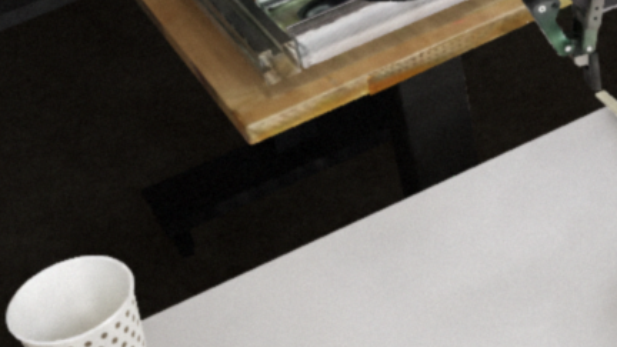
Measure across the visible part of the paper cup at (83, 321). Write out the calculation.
Physical size ≈ 8.4 cm
Endpoints: (14, 335), (138, 310)
Size in pixels = √((138 - 14)² + (335 - 310)²) = 126 px
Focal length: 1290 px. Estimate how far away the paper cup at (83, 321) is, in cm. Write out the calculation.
Distance from the camera = focal length × physical size / size in pixels = 1290 × 8.4 / 126 = 86.0 cm
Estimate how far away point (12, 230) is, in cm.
260.4
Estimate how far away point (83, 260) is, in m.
0.922
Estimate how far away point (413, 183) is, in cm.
170.1
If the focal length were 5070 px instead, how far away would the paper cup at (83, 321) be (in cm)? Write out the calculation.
Distance from the camera = focal length × physical size / size in pixels = 5070 × 8.4 / 126 = 338.0 cm
